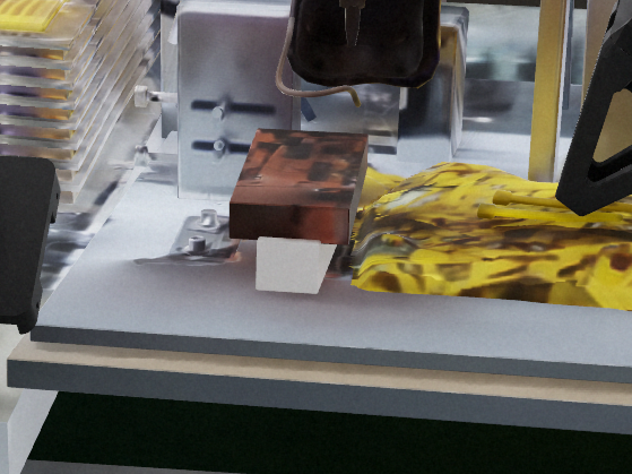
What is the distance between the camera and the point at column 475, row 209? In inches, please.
40.4
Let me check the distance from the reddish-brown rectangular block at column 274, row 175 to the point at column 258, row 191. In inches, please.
0.7
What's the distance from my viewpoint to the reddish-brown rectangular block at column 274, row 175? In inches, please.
38.9
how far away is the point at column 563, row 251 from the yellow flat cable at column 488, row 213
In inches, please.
1.6
